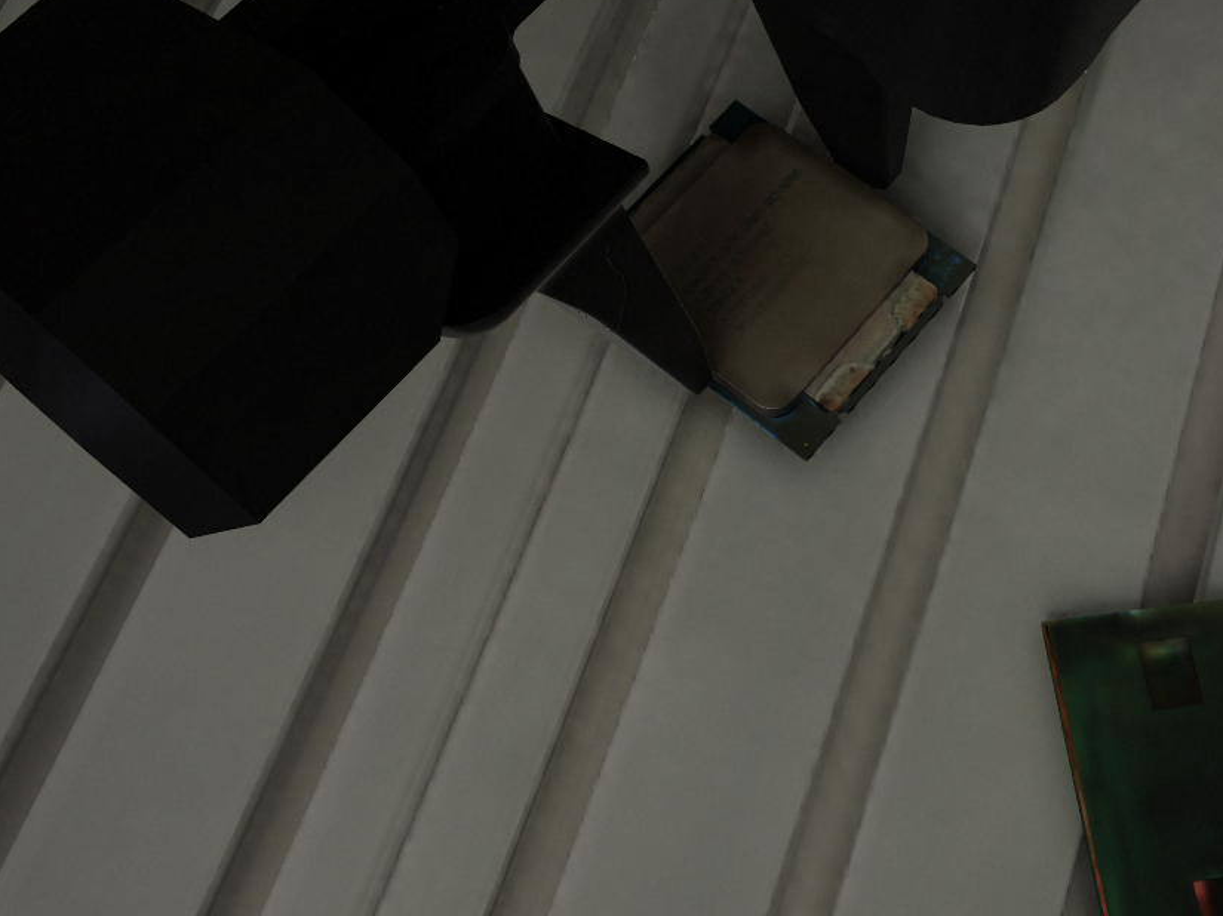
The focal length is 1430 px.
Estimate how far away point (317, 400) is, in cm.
13.9
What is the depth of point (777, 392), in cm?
22.7
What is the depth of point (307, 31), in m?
0.150
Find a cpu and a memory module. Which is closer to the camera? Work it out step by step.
Cpu: pixel (802, 323), depth ≈ 23.2 cm
Memory module: pixel (1214, 836), depth ≈ 20.7 cm
Compare the depths: 20.7 < 23.2
Closer: memory module
